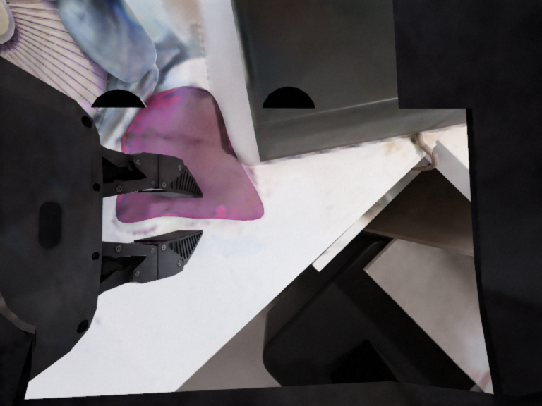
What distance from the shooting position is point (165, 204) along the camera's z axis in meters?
0.204

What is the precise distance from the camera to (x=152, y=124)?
207 millimetres

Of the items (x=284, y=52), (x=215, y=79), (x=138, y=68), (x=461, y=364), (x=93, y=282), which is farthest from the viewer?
(x=461, y=364)

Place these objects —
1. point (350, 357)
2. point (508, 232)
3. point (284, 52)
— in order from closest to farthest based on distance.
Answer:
point (508, 232) → point (284, 52) → point (350, 357)

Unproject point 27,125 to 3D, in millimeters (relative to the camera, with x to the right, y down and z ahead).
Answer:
(-63, -20, 48)

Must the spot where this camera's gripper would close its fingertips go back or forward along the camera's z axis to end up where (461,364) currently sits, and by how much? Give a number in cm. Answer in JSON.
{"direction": "forward", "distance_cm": 29.1}

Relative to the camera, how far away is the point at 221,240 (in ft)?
0.685

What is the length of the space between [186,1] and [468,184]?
0.399m

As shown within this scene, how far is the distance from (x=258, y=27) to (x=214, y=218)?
0.594ft

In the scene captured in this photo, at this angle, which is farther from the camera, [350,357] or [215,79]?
[350,357]

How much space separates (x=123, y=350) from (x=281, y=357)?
22.78 inches

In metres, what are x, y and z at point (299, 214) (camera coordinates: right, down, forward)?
(0.032, 0.013, 0.209)

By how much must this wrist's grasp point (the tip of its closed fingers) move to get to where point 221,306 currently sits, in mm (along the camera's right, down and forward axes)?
(32, 103, 6)

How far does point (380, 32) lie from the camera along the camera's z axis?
15.8cm

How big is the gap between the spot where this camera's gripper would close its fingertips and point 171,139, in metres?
0.085

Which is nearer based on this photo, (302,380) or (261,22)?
(261,22)

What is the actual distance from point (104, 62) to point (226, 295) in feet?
0.825

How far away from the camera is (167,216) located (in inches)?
8.29

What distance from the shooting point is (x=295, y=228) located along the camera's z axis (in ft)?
0.683

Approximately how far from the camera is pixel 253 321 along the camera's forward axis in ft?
3.052

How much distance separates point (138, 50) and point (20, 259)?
21.6 cm

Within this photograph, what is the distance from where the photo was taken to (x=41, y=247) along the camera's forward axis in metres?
0.050

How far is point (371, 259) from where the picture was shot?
0.629 metres

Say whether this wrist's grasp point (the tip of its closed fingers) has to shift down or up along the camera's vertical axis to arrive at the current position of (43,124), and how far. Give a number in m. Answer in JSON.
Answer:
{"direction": "up", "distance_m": 0.034}

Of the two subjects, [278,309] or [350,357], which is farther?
[278,309]

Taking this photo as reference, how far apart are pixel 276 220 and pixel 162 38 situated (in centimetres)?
25.2

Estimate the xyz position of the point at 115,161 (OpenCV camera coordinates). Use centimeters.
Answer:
(-8.0, -2.2, 9.6)
